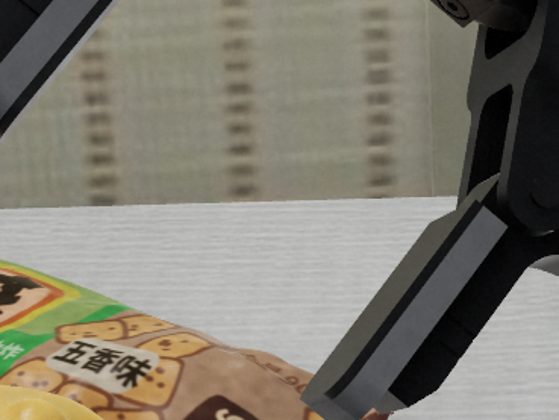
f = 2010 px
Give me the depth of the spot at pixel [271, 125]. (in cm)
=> Estimated at 93.5 cm.
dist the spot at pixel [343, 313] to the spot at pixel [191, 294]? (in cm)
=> Roughly 5.5 cm.
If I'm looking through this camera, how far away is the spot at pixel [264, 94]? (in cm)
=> It's roughly 92.9 cm from the lens.
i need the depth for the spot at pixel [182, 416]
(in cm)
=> Its depth is about 56.2 cm.
